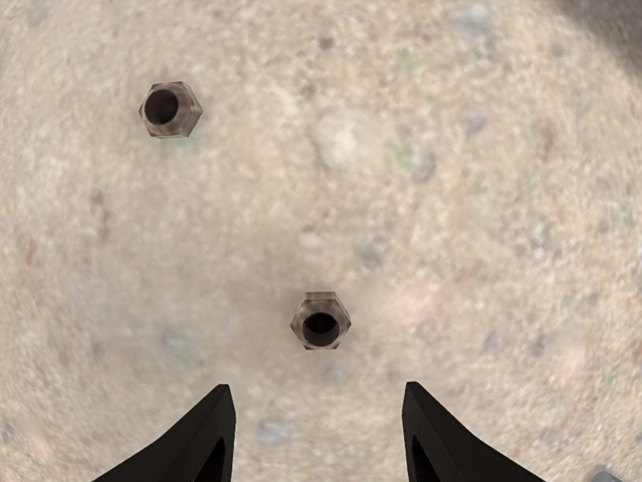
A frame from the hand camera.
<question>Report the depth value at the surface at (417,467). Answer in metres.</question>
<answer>0.087 m.</answer>
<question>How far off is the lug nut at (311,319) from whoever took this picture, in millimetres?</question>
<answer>146 mm.</answer>
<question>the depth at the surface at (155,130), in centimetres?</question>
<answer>12.7 cm.</answer>
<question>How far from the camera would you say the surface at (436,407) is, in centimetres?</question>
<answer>8.4 cm.</answer>
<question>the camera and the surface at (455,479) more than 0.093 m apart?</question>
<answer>Nope.</answer>
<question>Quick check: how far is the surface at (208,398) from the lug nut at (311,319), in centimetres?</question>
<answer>6.1 cm.</answer>
